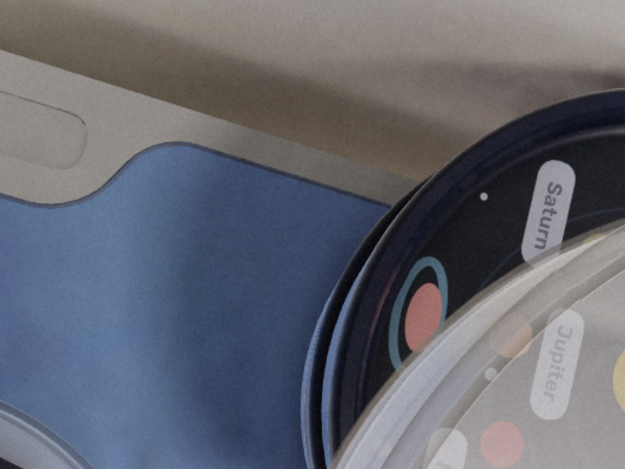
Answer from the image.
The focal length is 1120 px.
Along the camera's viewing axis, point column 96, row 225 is 274 millimetres out.
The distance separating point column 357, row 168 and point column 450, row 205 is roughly 80 millimetres.
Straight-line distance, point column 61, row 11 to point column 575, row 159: 151 millimetres.
